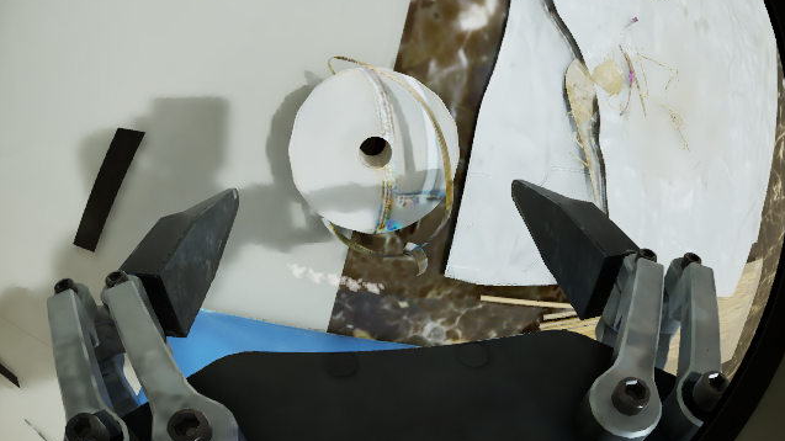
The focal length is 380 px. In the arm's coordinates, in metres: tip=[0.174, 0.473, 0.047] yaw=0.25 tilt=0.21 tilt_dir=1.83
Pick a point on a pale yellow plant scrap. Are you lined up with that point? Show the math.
Pale yellow plant scrap: pixel (611, 79)
Where the gripper would land: (369, 151)
Gap right in the picture ≈ 0.152 m
Gap up in the picture ≈ 0.045 m
Picture right, in the arm's axes = (cos(yaw), sin(yaw)) = (cos(0.25), sin(0.25)) = (0.969, 0.247)
Picture up, in the arm's axes = (-sin(yaw), cos(yaw)) = (-0.247, 0.969)
Move = gap right × picture right + gap up × picture up = 0.152 × (0.969, 0.247) + 0.045 × (-0.247, 0.969) = (0.136, 0.081) m
New position = tip + move = (0.174, 0.473) + (0.136, 0.081) = (0.310, 0.554) m
Distance to move = √(0.136² + 0.081²) = 0.158 m
Lined up (within 0.02 m)? 0.158 ≥ 0.02, so no
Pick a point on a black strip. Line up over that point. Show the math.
Black strip: pixel (88, 230)
Where the gripper would land: (369, 151)
Gap right in the picture ≈ -0.203 m
Gap up in the picture ≈ -0.047 m
Picture right, in the arm's axes = (cos(yaw), sin(yaw)) = (cos(0.25), sin(0.25)) = (0.969, 0.247)
Picture up, in the arm's axes = (-sin(yaw), cos(yaw)) = (-0.247, 0.969)
Move = gap right × picture right + gap up × picture up = -0.203 × (0.969, 0.247) + (-0.047) × (-0.247, 0.969) = (-0.185, -0.096) m
New position = tip + move = (0.174, 0.473) + (-0.185, -0.096) = (-0.011, 0.377) m
Distance to move = √((-0.185)² + (-0.096)²) = 0.208 m
Lined up already (within 0.02 m)? 0.208 ≥ 0.02, so no
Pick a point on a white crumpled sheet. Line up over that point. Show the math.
White crumpled sheet: pixel (727, 100)
Where the gripper would land: (369, 151)
Gap right in the picture ≈ 0.297 m
Gap up in the picture ≈ 0.042 m
Picture right, in the arm's axes = (cos(yaw), sin(yaw)) = (cos(0.25), sin(0.25)) = (0.969, 0.247)
Picture up, in the arm's axes = (-sin(yaw), cos(yaw)) = (-0.247, 0.969)
Move = gap right × picture right + gap up × picture up = 0.297 × (0.969, 0.247) + 0.042 × (-0.247, 0.969) = (0.277, 0.114) m
New position = tip + move = (0.174, 0.473) + (0.277, 0.114) = (0.451, 0.587) m
Distance to move = √(0.277² + 0.114²) = 0.300 m
Lined up already (within 0.02 m)? 0.300 ≥ 0.02, so no
